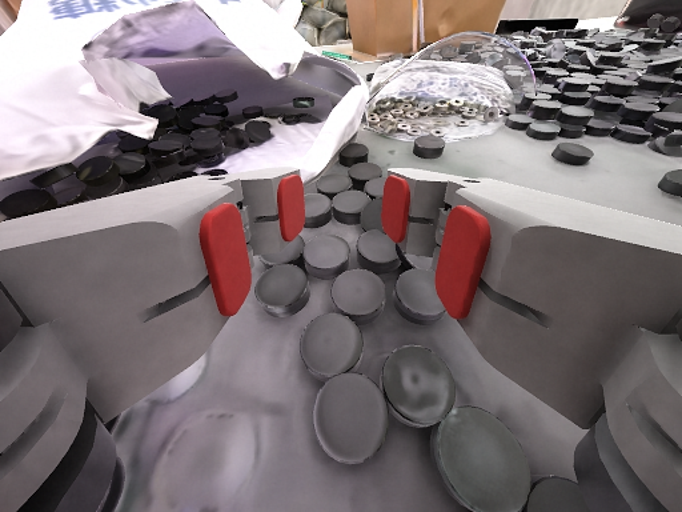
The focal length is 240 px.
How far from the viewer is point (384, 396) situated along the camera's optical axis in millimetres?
112

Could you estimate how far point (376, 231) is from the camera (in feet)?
0.601

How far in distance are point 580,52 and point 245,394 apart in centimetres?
79.0

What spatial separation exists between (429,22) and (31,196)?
0.803m

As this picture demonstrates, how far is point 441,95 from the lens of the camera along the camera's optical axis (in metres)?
0.365

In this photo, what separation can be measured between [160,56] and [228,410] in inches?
14.04

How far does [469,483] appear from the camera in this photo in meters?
0.091

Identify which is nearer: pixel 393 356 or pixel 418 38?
pixel 393 356

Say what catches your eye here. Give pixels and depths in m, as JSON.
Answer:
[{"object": "black disc", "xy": [566, 150], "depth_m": 0.255}, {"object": "dark grey disc", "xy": [325, 352], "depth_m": 0.126}, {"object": "clear plastic bag", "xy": [466, 82], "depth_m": 0.369}]

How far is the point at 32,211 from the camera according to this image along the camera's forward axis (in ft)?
0.672

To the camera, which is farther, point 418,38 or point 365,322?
point 418,38

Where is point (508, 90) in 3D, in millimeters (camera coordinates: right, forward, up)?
(263, 372, 261)

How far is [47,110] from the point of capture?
0.215 metres

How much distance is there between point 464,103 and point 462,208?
15.56 inches

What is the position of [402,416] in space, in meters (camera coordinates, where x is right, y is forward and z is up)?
(0.028, 0.106, -0.072)

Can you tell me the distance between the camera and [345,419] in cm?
10.6

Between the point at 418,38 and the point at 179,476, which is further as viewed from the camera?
the point at 418,38

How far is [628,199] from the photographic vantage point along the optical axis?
0.703 feet
